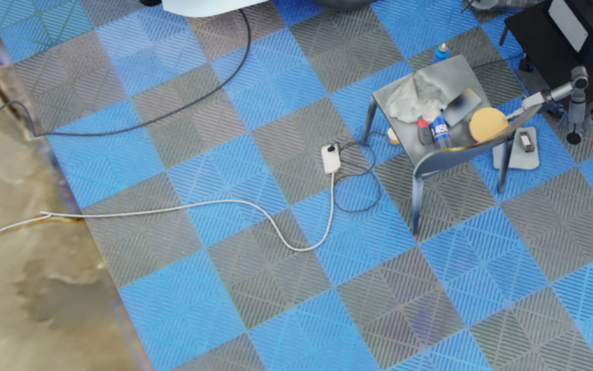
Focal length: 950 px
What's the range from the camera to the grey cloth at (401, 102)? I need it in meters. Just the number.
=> 3.71
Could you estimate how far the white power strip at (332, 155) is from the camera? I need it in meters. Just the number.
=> 4.12
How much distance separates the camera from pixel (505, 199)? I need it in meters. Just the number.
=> 4.08
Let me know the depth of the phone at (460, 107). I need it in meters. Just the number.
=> 3.75
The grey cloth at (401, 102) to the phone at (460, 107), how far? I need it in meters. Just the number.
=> 0.24
